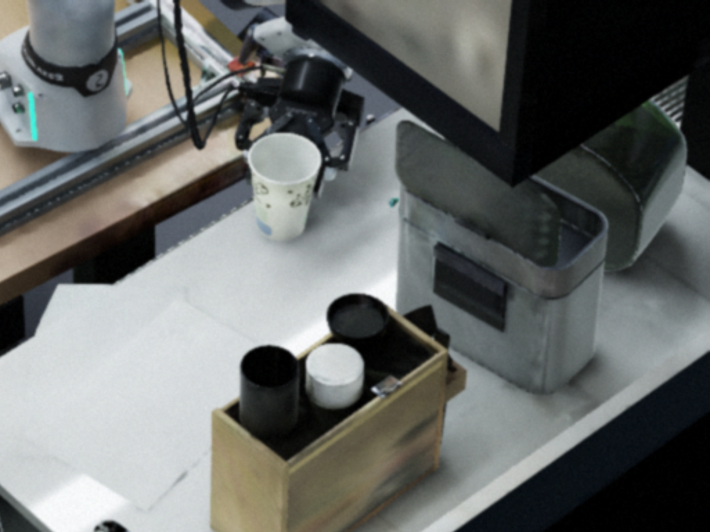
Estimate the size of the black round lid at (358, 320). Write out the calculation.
Real span ≈ 6.9 cm
Endpoints: (326, 320), (388, 320)
Span in the image = 388 − 326 = 62 px
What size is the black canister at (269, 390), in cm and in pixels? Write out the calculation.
Real span ≈ 10.3 cm
Endpoints: (269, 345), (269, 439)
Span in the image = 439 − 345 = 94 px
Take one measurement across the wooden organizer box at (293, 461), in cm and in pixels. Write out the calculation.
Real span ≈ 33.4 cm
Endpoints: (210, 523), (446, 350)
Span in the image = √((446 − 210)² + (523 − 350)²) = 293 px
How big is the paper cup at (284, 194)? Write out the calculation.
Real span ≈ 13.4 cm
Endpoints: (284, 133), (284, 240)
Span in the image = 240 − 133 = 107 px
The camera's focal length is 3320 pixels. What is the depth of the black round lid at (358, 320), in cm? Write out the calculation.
Depth = focal length × real span / span in the image = 3320 × 6.9 / 62 = 369.5 cm
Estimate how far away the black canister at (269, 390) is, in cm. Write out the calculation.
Depth = focal length × real span / span in the image = 3320 × 10.3 / 94 = 363.8 cm
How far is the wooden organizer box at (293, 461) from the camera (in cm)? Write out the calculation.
Depth = focal length × real span / span in the image = 3320 × 33.4 / 293 = 378.5 cm
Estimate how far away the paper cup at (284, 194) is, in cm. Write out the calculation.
Depth = focal length × real span / span in the image = 3320 × 13.4 / 107 = 415.8 cm
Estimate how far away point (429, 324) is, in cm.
375.1
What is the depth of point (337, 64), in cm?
411.3
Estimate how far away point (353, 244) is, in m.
4.106
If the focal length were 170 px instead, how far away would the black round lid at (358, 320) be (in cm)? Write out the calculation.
Depth = focal length × real span / span in the image = 170 × 6.9 / 62 = 18.9 cm
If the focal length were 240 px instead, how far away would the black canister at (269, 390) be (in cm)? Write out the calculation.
Depth = focal length × real span / span in the image = 240 × 10.3 / 94 = 26.3 cm
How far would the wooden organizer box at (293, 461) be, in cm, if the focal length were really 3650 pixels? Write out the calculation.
Depth = focal length × real span / span in the image = 3650 × 33.4 / 293 = 416.1 cm
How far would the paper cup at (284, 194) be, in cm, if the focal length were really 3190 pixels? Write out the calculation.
Depth = focal length × real span / span in the image = 3190 × 13.4 / 107 = 399.5 cm
